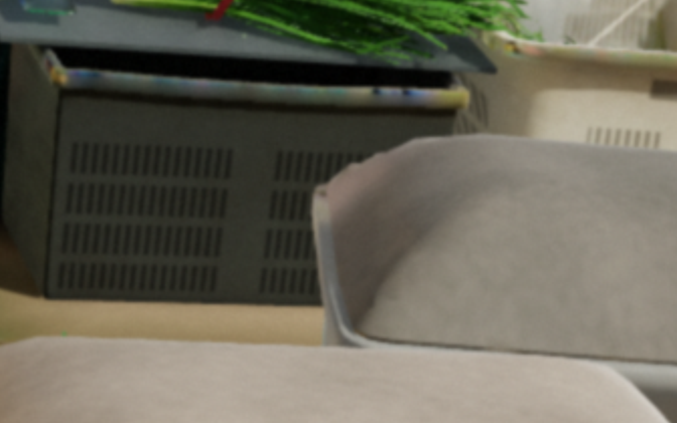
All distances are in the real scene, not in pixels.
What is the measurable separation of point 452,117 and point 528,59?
0.12 m

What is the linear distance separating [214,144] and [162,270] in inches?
6.66

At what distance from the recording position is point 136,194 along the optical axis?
4043 mm

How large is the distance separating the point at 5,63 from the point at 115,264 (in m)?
0.44

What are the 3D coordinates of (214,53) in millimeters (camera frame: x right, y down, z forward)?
(-148, -189, 4069)

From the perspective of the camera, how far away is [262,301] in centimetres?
413.8

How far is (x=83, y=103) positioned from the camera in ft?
13.09

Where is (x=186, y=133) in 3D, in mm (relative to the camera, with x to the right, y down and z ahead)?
(-180, -92, 4034)

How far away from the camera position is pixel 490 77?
13.908ft

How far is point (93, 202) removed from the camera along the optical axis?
403.2cm

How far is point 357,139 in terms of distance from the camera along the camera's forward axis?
4.09 meters

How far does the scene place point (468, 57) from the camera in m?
4.18

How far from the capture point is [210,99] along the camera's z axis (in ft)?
13.20

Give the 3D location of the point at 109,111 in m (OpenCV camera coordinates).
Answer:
(-0.268, -0.117, 3.999)

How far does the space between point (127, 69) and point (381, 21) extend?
1.242 ft

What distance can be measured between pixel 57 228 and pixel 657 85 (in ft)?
2.48

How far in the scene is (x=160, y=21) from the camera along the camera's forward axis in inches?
164.38

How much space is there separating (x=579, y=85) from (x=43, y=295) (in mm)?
699
